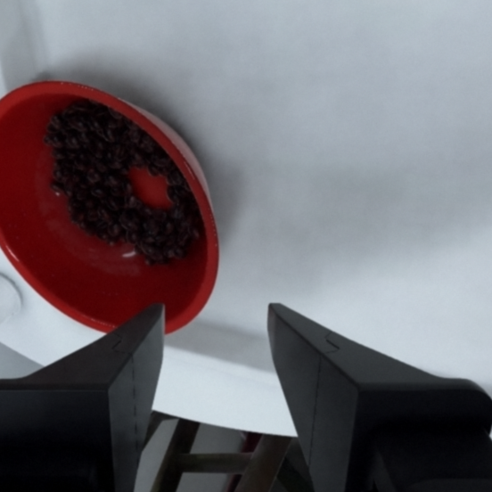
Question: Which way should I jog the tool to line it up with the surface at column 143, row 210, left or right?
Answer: left

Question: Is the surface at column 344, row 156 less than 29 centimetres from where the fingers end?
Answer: yes

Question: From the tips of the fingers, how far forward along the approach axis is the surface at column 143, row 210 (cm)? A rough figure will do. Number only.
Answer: 15

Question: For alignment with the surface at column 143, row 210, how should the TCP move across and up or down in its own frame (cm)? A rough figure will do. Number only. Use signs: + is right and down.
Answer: -4, 3

